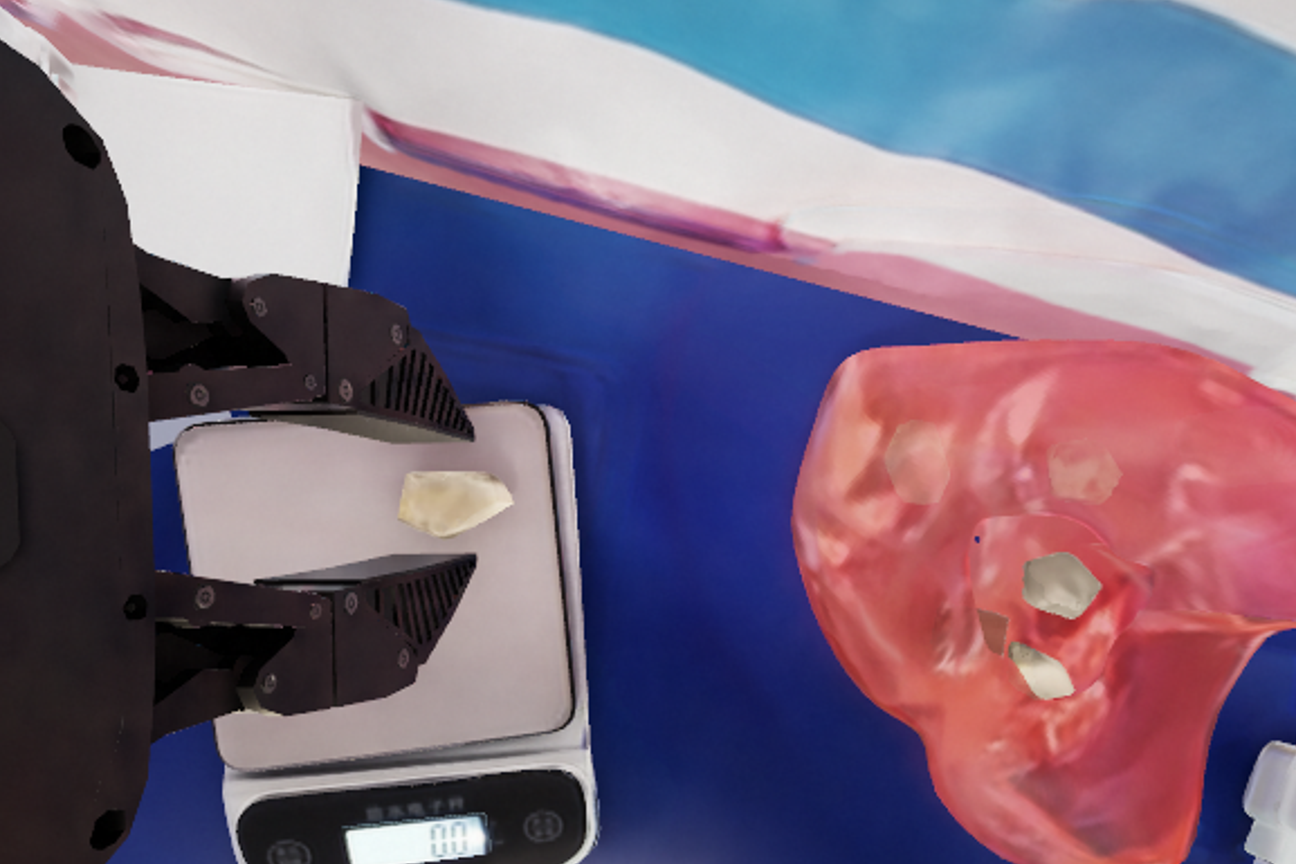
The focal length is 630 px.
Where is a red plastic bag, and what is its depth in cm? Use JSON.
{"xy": [1137, 463], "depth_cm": 24.7}
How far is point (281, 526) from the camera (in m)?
0.218
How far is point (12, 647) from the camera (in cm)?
5.5
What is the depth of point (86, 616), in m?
0.062
